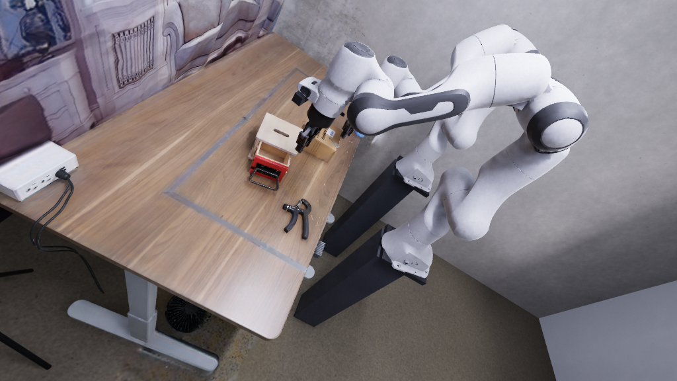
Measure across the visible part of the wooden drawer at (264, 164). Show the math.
Real size ≈ 11.4 cm
Edge pixels: (253, 160), (285, 173)
Apparent size = √((285 - 253)² + (173 - 160)²) = 35 px
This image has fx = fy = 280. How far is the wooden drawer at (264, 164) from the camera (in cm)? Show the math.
Depth = focal length · real size / apparent size = 280 · 11.4 / 35 = 91.2 cm
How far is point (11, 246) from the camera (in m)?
1.228
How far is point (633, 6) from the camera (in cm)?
120.1
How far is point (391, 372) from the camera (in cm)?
171.6
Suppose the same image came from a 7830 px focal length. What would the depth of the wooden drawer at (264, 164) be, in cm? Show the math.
Depth = focal length · real size / apparent size = 7830 · 11.4 / 35 = 2550.3 cm
